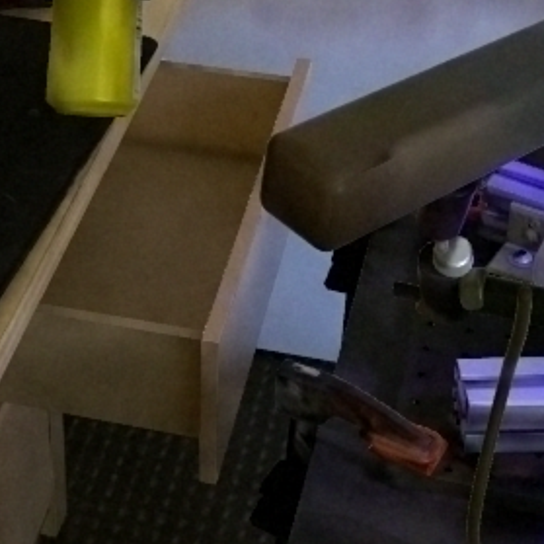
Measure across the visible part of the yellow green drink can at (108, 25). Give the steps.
True span: about 6.3 cm
Edges: (53, 23), (142, 27)
Span in the image = sqrt((142 - 53)^2 + (27 - 23)^2) = 89 px
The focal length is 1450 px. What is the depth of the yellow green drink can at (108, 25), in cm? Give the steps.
Distance = focal length * true span / span in the image = 1450 * 6.3 / 89 = 102.6 cm
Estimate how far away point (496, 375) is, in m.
0.851
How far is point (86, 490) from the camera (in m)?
1.820
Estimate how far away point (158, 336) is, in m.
1.035
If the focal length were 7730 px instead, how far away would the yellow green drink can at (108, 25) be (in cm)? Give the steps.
Distance = focal length * true span / span in the image = 7730 * 6.3 / 89 = 547.2 cm
